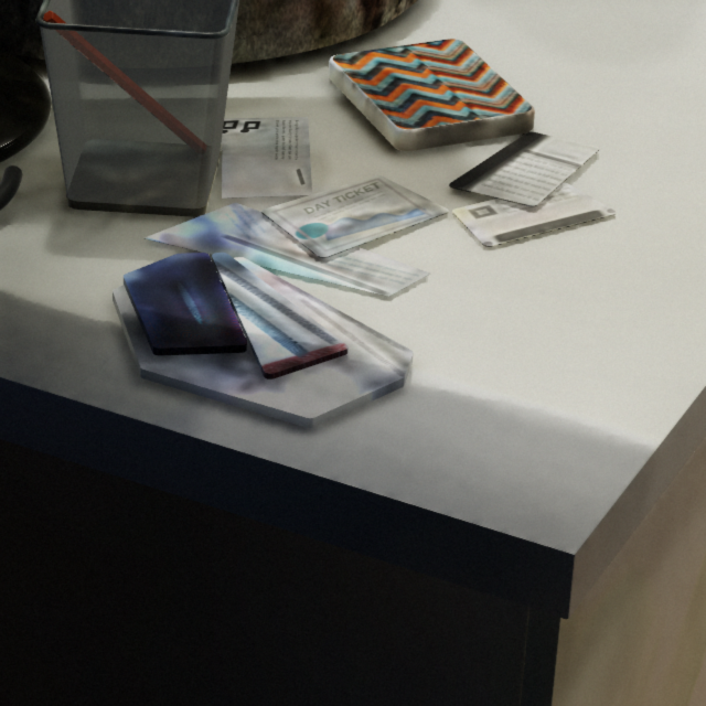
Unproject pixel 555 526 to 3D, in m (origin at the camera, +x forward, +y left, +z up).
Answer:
(1.175, -0.086, -0.074)

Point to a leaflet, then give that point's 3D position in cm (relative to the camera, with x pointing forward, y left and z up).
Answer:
(231,221), at (139.5, 6.1, 6.6)

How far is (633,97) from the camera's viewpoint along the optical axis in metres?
1.545

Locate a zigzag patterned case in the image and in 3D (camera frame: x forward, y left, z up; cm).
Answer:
(430, 110), at (148.8, -4.2, 13.0)

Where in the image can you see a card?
[511,173]

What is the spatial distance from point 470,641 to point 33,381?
0.285 m

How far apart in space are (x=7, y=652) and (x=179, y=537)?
0.158m

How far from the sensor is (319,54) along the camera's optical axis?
157.8cm

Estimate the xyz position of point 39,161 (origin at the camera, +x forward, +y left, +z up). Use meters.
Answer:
(1.449, 0.164, 0.100)

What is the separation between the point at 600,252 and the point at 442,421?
7.31 inches

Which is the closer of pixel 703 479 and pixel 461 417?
pixel 461 417

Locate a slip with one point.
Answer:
(258, 152)

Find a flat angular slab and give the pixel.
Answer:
[345, 378]

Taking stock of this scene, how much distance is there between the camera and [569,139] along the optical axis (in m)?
1.496

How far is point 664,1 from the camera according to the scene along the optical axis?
1663 millimetres

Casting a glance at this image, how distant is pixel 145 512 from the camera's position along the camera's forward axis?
1.465m

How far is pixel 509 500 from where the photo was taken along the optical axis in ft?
3.906

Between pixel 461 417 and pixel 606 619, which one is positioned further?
pixel 606 619

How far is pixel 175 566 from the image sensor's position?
1473 mm

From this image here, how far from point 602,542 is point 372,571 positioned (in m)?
0.246

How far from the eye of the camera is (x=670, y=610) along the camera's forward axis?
1.582 meters

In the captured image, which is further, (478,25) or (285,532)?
(478,25)
